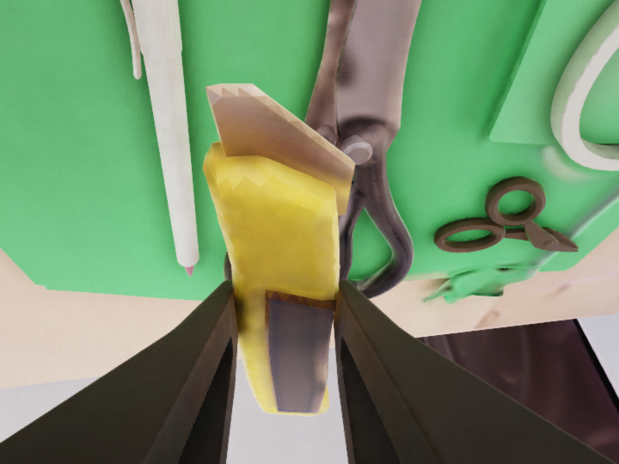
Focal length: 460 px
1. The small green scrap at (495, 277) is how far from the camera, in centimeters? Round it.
26
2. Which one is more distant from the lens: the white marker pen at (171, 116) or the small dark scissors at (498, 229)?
small dark scissors
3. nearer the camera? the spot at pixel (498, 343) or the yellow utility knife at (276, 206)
yellow utility knife at (276, 206)
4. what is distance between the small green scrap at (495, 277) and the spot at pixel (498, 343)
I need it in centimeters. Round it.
64
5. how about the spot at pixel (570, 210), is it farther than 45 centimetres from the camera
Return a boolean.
false
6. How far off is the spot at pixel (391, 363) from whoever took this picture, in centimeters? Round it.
7
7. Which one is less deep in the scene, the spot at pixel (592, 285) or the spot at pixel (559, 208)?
spot at pixel (559, 208)
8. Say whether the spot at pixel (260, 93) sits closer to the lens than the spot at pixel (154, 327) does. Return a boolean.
true
